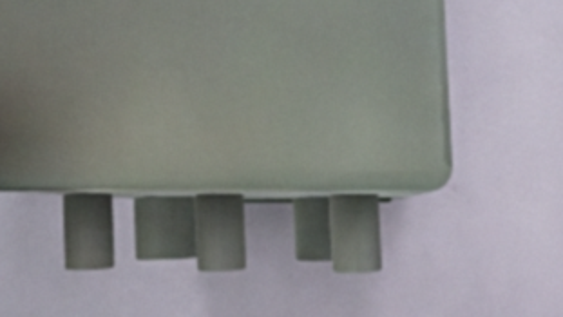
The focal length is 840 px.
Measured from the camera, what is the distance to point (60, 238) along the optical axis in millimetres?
297

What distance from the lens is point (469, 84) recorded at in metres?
0.28

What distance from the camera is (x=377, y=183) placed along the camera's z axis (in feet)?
0.43

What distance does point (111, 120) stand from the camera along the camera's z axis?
0.14 metres

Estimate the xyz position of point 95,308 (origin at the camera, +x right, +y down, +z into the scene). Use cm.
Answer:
(-6.4, 5.2, 29.4)

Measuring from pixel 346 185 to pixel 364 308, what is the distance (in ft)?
0.52

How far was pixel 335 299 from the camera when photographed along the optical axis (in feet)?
0.94

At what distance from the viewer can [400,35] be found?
5.24 inches

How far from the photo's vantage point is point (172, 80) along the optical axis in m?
0.14

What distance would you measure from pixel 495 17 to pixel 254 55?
171mm

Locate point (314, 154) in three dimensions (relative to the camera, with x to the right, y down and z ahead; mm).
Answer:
(5, -1, 133)

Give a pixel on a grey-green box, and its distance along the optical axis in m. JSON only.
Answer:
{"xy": [151, 40], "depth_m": 0.138}

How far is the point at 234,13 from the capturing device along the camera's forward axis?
137 millimetres
